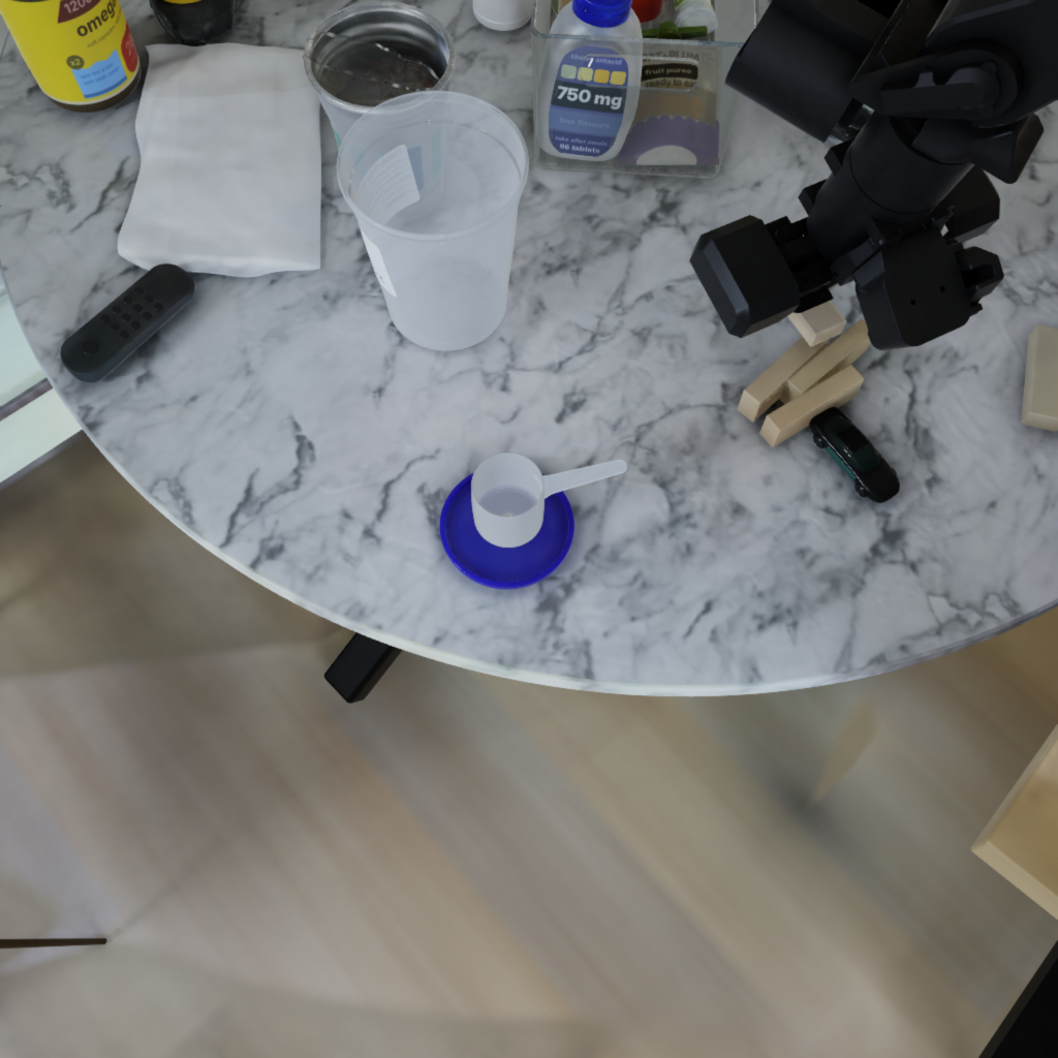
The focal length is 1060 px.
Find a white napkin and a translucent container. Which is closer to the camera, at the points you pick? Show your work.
White napkin: at (216, 100), depth ≈ 83.5 cm
Translucent container: at (433, 194), depth ≈ 72.4 cm
Depths: 72.4 < 83.5
Closer: translucent container
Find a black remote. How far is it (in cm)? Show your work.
Position in the image: (166, 297)
Opposite edges: (70, 372), (184, 269)
Size in pixels = √((184 - 70)² + (372 - 269)²) = 154 px
Real size ≈ 11.0 cm
Distance from the camera = focal length × real size / size in pixels = 1060 × 11.0 / 154 = 75.7 cm
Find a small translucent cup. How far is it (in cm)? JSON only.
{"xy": [518, 496], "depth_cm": 69.1}
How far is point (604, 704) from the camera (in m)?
1.379
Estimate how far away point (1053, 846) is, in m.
0.544
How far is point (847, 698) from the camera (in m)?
1.379
